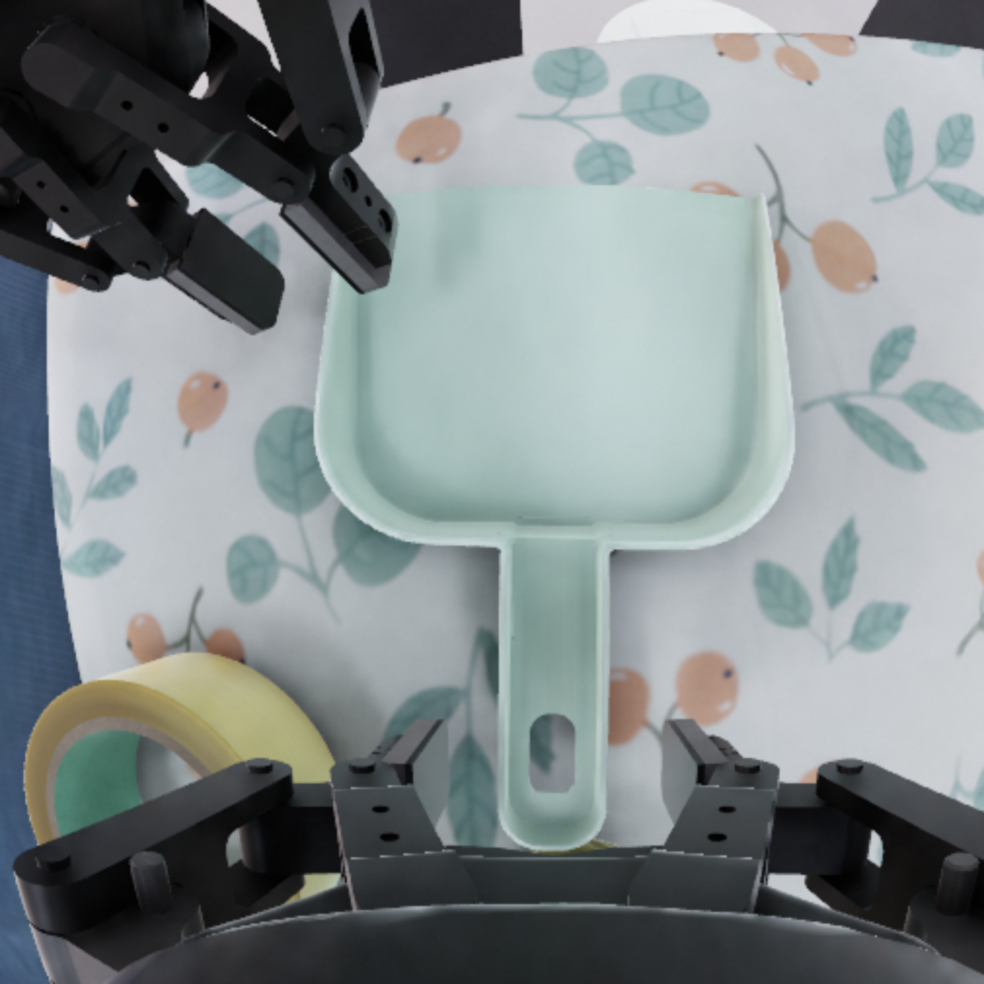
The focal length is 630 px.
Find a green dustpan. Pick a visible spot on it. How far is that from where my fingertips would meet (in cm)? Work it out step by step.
Where the fingertips would meet: at (555, 763), depth ≈ 14.3 cm
Green dustpan: at (564, 386), depth ≈ 18.9 cm
Ahead = object depth - fingertip depth = 18.9 - 14.3 = 4.6 cm
Right of the fingertips ≈ 0.3 cm
Down from the fingertips ≈ -9.8 cm
Distance = √(ahead² + right² + down²) = √(4.6² + 0.3² + (-9.8)²) = 10.8 cm
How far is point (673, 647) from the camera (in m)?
0.18
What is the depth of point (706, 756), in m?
0.12
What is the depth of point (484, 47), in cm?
32.6
